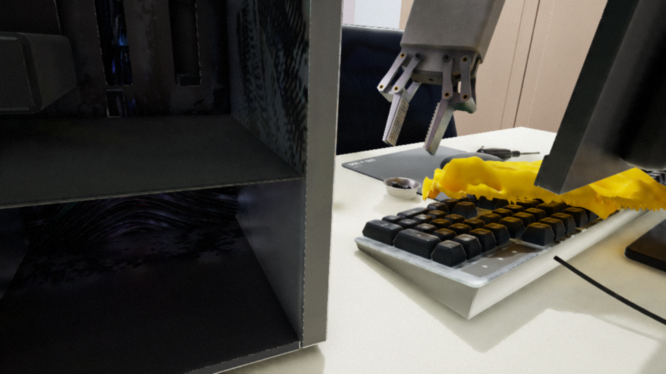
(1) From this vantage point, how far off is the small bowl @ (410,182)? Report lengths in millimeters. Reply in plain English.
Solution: That's 475 millimetres.
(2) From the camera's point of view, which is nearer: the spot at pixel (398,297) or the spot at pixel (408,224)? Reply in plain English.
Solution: The nearer one is the spot at pixel (398,297).
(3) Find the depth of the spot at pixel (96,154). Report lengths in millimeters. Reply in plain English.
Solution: Close to 194 millimetres.
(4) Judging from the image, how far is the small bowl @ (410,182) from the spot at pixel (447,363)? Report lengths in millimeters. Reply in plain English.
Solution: The distance is about 282 millimetres.
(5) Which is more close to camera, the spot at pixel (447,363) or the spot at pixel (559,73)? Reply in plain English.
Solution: Closer: the spot at pixel (447,363)
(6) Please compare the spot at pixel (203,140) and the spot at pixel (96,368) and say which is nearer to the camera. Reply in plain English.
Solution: The spot at pixel (96,368) is in front.
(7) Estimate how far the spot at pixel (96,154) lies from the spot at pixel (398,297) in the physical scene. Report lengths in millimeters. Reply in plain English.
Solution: Just about 204 millimetres.
